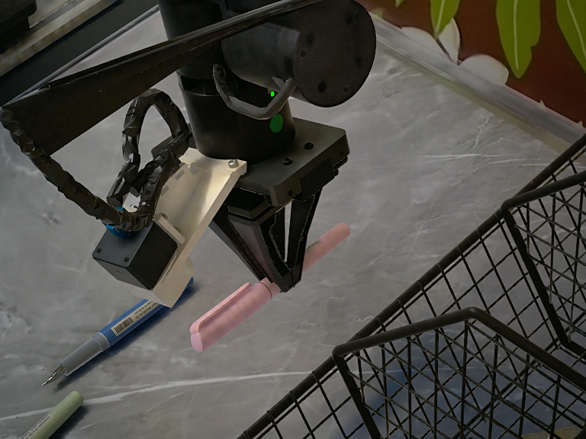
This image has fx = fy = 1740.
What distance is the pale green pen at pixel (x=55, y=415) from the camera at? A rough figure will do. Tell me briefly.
Roughly 106 cm from the viewpoint.

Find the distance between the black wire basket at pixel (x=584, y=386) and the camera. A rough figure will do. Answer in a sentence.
I'd say 57 cm.

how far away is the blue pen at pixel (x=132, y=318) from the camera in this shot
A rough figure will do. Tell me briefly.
Depth: 111 cm.

